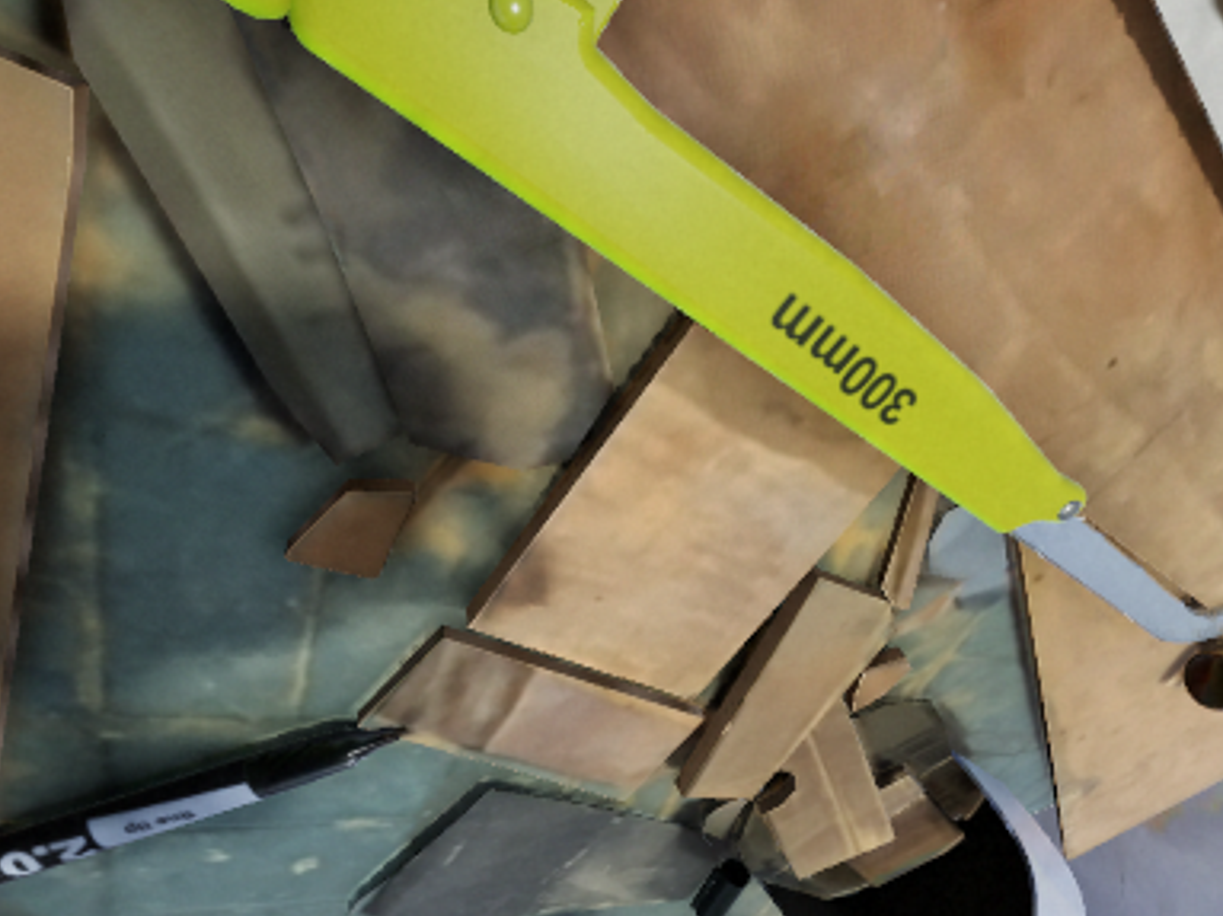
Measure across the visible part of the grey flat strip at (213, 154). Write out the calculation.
Actual size ≈ 2.3 cm
Edge pixels: (150, 186), (280, 121)
Apparent size = √((280 - 150)² + (186 - 121)²) = 145 px
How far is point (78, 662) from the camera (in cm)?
16.7
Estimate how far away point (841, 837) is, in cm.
30.1
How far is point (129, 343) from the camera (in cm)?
13.1
